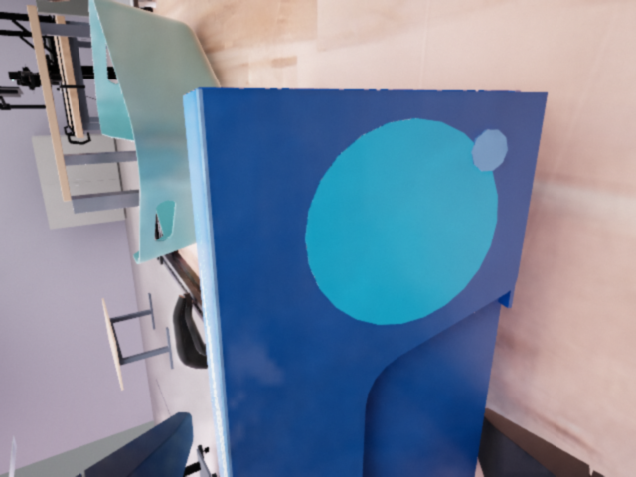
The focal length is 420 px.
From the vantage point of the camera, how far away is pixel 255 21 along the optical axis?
27.3cm

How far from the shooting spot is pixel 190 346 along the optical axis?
0.47 meters

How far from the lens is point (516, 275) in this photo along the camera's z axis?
0.09m

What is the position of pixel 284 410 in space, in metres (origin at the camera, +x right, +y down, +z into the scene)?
(-0.007, 0.034, 0.083)

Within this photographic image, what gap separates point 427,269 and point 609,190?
0.07 metres

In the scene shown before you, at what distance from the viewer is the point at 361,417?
0.09 meters

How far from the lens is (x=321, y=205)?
0.07 meters

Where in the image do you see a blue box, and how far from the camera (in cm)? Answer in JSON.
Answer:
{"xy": [357, 309], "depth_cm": 8.1}

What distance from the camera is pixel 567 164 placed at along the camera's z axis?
0.391ft

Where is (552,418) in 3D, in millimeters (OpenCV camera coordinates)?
(76, 58, 136)

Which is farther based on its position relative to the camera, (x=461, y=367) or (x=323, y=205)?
(x=461, y=367)

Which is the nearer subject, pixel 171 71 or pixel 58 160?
pixel 171 71

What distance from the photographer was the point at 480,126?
0.08 metres

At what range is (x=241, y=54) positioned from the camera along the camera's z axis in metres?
0.30

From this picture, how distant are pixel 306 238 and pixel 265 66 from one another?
22.9cm

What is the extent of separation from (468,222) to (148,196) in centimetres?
24.4

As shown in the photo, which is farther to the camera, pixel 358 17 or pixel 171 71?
pixel 171 71

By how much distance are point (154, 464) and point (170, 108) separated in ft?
0.79
